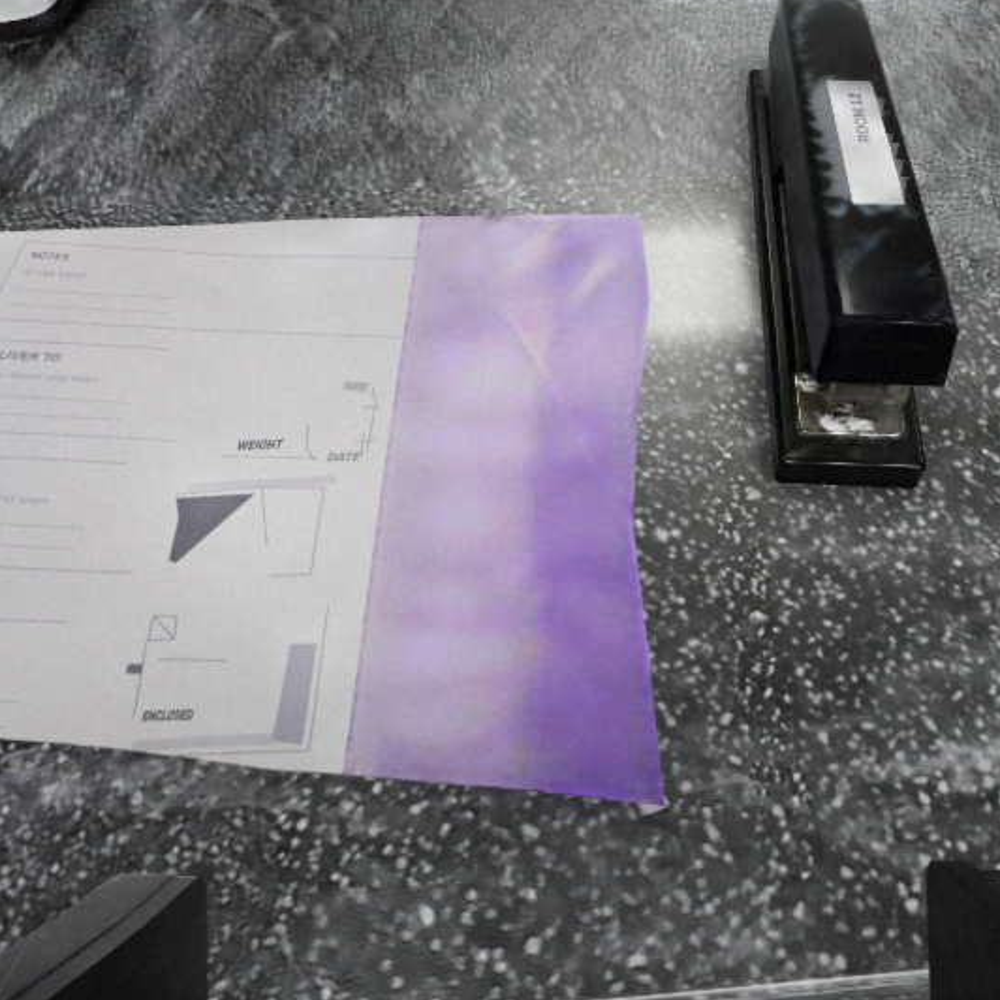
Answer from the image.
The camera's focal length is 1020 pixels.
[INFO] in-plane offset from the gripper axis to the black stapler at 858,343 (mm): 63 right, 85 up
[INFO] depth at the point at 576,42 (mm): 372
[INFO] left/right shift for the point at 576,42 (mm): 3 right
[INFO] the point at 908,677 left-right relation to gripper: right
